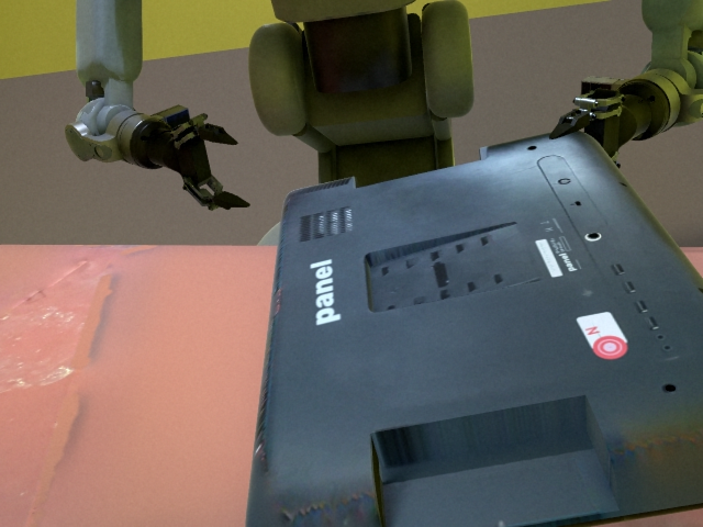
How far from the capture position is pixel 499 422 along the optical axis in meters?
0.448

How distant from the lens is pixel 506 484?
1.422 ft

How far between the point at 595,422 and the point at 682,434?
0.154ft

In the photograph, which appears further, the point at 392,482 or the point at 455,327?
the point at 455,327

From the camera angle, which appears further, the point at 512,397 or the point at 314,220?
the point at 314,220

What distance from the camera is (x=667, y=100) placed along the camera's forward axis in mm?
822

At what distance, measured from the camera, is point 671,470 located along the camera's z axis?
15.65 inches

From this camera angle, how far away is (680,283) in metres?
0.505

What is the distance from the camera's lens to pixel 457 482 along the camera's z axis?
1.454ft

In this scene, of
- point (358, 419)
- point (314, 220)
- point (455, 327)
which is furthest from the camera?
point (314, 220)

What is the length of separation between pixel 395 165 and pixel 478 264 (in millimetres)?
521

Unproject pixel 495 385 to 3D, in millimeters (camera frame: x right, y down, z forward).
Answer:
(94, 79, 460)

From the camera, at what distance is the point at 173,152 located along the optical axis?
37.67 inches

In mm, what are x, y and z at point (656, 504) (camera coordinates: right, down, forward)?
(172, 136, 400)

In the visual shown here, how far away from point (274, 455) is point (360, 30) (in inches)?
21.26

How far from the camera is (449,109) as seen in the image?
2.858ft

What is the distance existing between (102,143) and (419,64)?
1.474 feet

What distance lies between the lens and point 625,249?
1.796 ft

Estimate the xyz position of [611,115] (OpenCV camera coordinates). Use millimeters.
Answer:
(278, -158, 761)

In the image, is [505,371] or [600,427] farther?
[505,371]

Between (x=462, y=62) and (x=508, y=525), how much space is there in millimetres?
570

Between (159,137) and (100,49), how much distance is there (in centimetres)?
17.5

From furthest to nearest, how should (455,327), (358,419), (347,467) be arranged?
(455,327), (358,419), (347,467)
